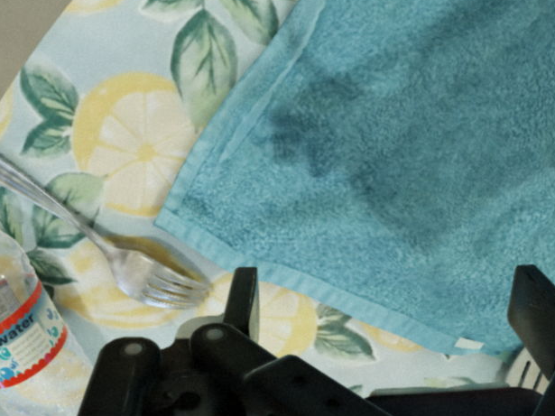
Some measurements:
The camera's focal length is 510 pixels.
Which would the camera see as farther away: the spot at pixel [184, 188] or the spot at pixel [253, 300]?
The spot at pixel [184, 188]
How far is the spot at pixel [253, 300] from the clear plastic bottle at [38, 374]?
184 millimeters
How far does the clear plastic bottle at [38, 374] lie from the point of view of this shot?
251 millimeters
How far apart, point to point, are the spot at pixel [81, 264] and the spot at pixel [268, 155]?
131 millimeters
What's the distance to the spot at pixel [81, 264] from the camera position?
285 millimeters
